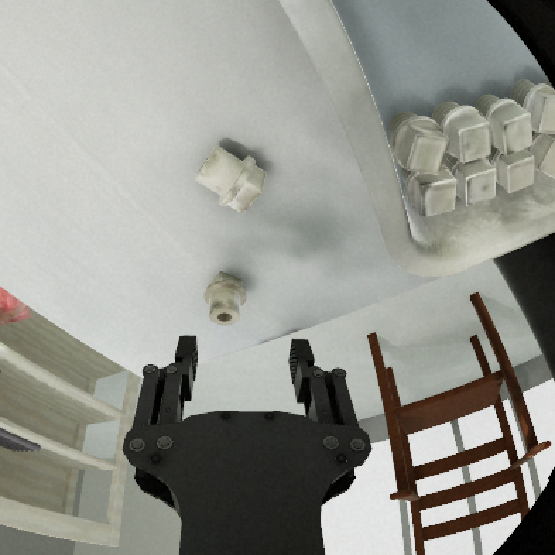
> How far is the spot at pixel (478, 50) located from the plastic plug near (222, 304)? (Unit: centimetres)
19.7 cm
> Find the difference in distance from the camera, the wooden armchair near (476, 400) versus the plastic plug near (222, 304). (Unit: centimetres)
100.3 cm
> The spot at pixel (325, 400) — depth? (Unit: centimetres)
13.6 cm
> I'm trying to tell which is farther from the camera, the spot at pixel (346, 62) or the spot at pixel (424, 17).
the spot at pixel (424, 17)
